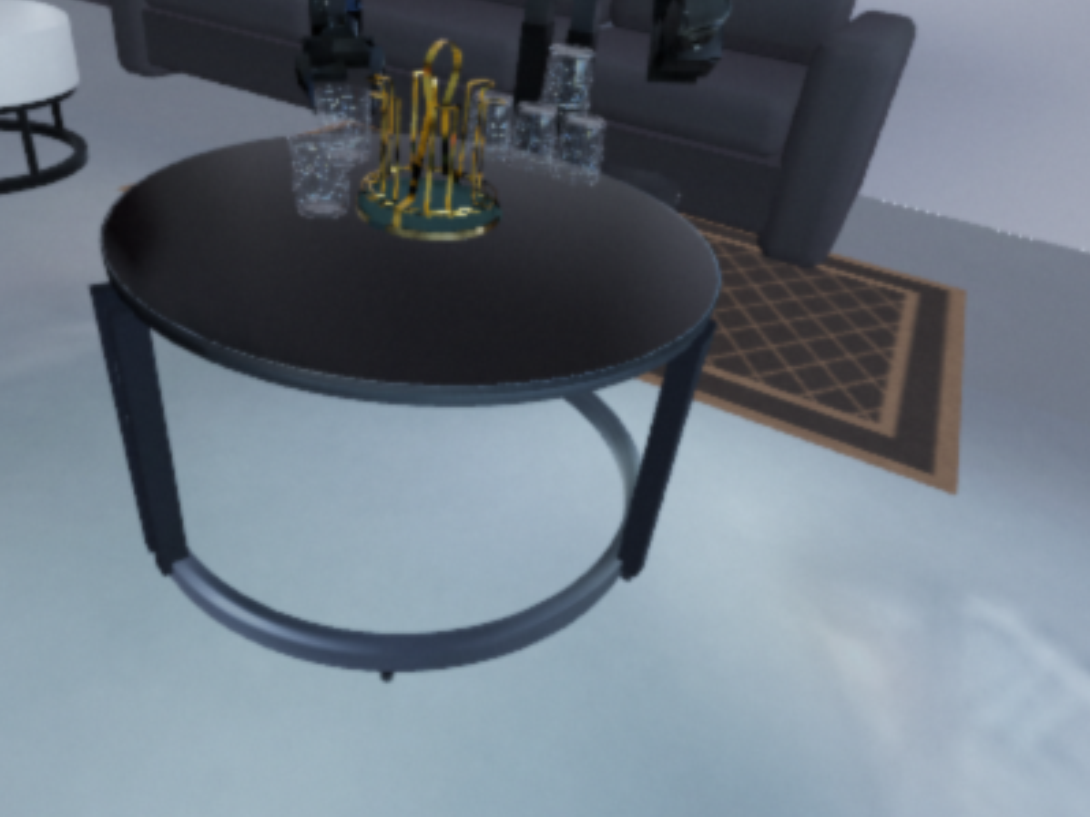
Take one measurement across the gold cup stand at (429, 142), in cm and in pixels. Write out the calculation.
Actual size ≈ 23.5 cm
Opposite edges: (428, 239), (432, 43)
Apparent size = √((432 - 428)² + (239 - 43)²) = 196 px
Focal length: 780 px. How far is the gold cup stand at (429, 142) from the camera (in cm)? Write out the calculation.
Depth = focal length · actual size / apparent size = 780 · 23.5 / 196 = 93.5 cm
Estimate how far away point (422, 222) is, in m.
1.039
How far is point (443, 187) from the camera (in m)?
1.154
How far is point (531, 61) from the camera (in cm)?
158.7
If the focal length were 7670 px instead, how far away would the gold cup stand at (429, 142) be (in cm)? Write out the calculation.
Depth = focal length · actual size / apparent size = 7670 · 23.5 / 196 = 919.6 cm
